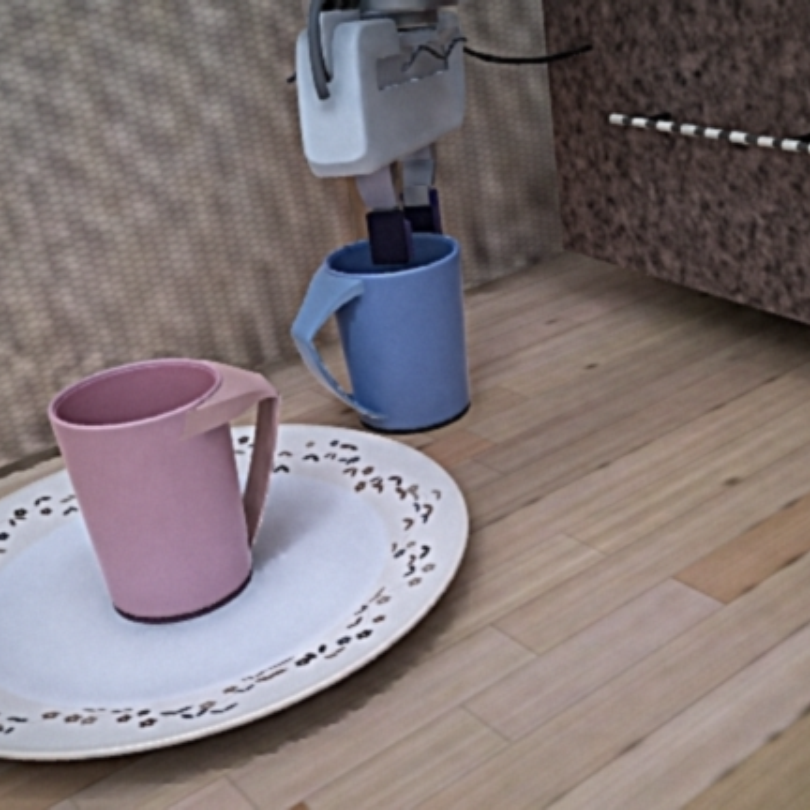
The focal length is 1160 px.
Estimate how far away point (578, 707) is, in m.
0.445
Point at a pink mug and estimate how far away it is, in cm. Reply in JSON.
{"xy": [169, 469], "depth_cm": 48.8}
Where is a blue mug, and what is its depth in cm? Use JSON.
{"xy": [402, 387], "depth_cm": 66.9}
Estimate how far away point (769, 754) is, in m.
0.411
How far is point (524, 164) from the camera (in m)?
0.891
